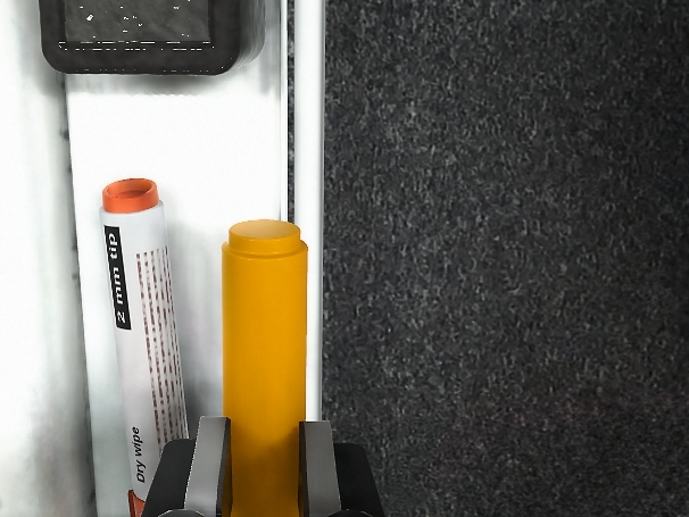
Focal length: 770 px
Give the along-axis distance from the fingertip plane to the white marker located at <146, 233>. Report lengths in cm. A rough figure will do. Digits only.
4
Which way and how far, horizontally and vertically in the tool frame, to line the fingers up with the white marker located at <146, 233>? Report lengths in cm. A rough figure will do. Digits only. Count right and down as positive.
(-3, -4)
